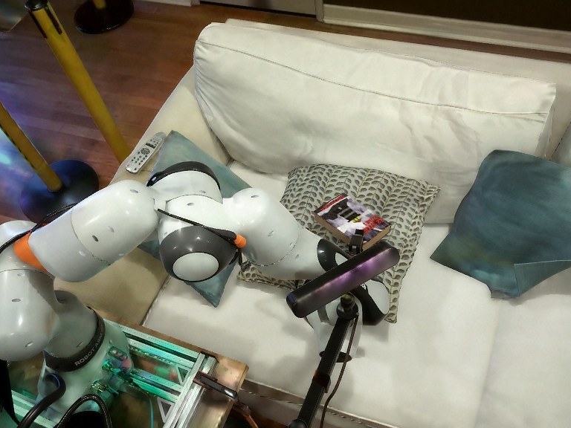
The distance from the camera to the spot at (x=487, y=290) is 1.5 metres.
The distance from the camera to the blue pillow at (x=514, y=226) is 1.4 metres.
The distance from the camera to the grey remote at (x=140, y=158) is 1.6 metres.
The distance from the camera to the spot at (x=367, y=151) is 1.6 metres.
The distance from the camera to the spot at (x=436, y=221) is 1.6 metres.
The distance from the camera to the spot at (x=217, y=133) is 1.8 metres.
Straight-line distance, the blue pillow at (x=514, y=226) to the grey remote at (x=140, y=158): 1.1 metres.
